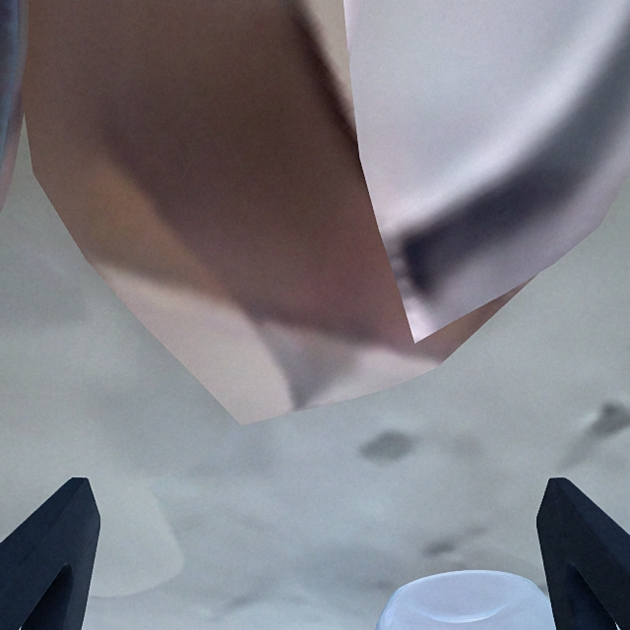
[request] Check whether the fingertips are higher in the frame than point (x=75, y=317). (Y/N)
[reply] N.
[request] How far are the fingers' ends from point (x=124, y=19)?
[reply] 9.1 cm in a straight line.
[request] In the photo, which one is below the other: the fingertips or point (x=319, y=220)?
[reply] The fingertips appear below point (x=319, y=220) in the photo.
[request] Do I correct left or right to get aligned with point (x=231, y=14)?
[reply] From what I can see, left.
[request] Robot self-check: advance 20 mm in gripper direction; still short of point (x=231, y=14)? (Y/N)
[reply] Y
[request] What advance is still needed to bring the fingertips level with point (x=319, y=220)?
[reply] Looks like 3.6 cm.
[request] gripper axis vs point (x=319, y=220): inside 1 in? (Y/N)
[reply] N
